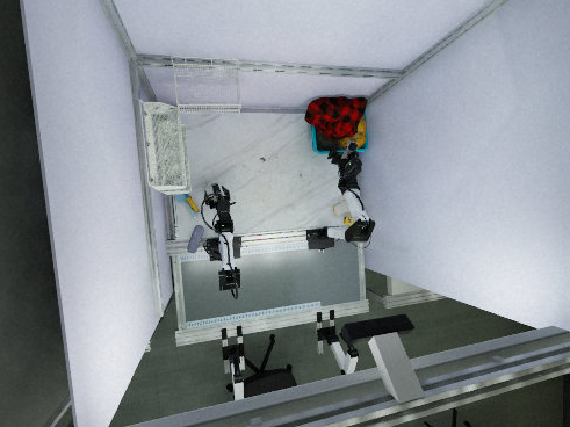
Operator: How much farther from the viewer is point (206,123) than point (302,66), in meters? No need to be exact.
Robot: approximately 0.2m
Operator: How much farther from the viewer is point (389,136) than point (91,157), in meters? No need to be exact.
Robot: approximately 0.9m
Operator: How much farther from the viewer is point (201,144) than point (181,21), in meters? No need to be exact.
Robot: approximately 0.5m
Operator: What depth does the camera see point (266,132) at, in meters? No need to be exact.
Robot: approximately 1.4m
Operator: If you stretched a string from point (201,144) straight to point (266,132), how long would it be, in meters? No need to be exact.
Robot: approximately 0.4m
